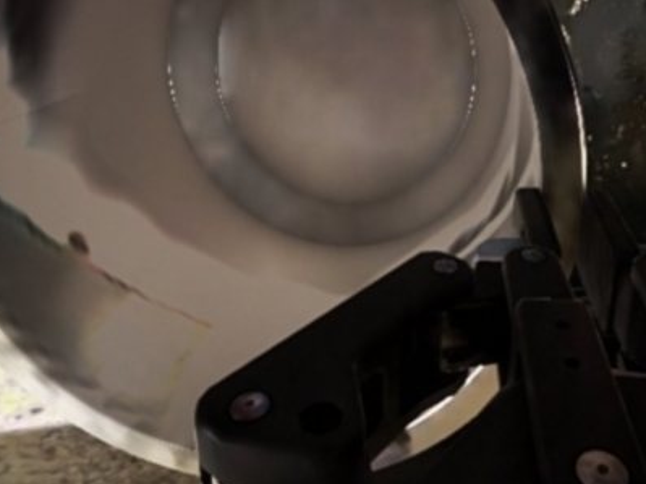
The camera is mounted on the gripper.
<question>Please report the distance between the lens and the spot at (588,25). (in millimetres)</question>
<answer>The depth at the spot at (588,25) is 426 millimeters.</answer>
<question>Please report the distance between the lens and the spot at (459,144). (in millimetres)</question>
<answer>The depth at the spot at (459,144) is 318 millimeters.</answer>
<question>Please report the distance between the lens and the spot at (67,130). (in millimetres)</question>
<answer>The depth at the spot at (67,130) is 253 millimeters.</answer>
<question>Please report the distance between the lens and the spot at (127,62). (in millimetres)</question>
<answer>The depth at the spot at (127,62) is 282 millimeters.</answer>
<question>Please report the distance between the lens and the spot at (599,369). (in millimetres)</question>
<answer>The depth at the spot at (599,369) is 81 millimeters.</answer>
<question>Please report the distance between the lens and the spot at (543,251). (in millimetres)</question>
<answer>The depth at the spot at (543,251) is 119 millimeters.</answer>
